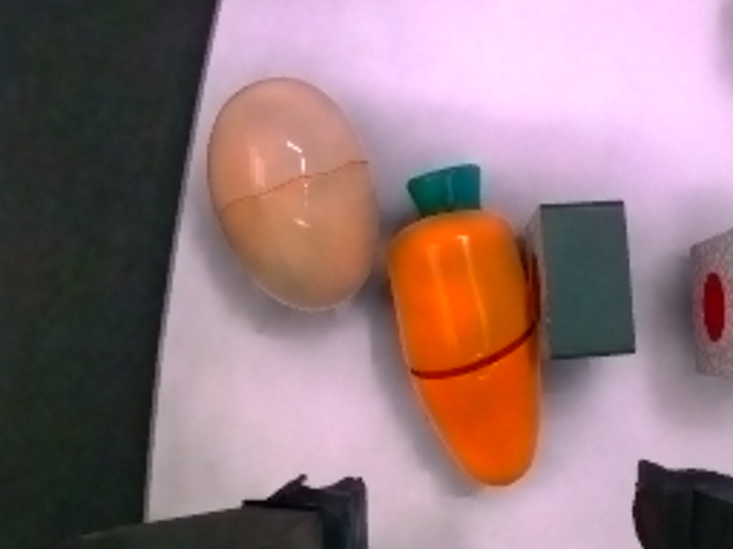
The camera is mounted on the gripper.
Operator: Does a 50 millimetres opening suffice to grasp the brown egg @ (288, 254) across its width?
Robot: Yes.
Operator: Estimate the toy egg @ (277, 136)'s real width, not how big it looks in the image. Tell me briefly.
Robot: 36 millimetres
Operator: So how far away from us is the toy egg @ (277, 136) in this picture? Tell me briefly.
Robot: Looks like 177 millimetres.
